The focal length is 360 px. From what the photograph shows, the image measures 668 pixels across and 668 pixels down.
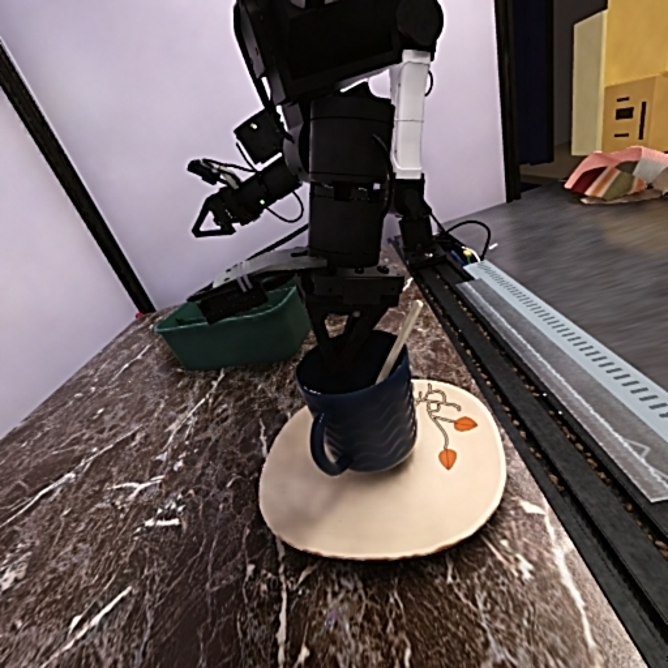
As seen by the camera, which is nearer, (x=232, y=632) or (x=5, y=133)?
(x=232, y=632)

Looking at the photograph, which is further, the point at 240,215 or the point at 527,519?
the point at 240,215

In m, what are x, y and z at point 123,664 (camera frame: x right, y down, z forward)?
(-0.138, 0.216, 0.233)

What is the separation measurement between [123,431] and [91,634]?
0.875ft

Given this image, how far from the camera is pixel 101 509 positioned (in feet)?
1.195

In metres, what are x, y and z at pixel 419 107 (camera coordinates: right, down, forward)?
(0.150, -0.397, 0.625)

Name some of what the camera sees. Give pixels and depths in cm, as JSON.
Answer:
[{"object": "flat stick", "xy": [393, 354], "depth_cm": 27.3}]

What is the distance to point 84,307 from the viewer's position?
2.717ft

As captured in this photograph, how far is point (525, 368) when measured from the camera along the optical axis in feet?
1.194

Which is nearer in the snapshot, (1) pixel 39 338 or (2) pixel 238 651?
(2) pixel 238 651

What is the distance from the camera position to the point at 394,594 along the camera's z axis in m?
0.223

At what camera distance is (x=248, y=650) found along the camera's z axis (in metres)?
0.220

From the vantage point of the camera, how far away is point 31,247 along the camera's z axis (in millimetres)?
736

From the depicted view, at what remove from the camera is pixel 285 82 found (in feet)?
0.682

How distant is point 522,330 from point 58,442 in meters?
0.639

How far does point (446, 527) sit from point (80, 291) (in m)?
0.921

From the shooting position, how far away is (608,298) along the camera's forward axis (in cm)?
42.6

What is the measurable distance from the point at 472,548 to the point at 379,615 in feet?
0.237
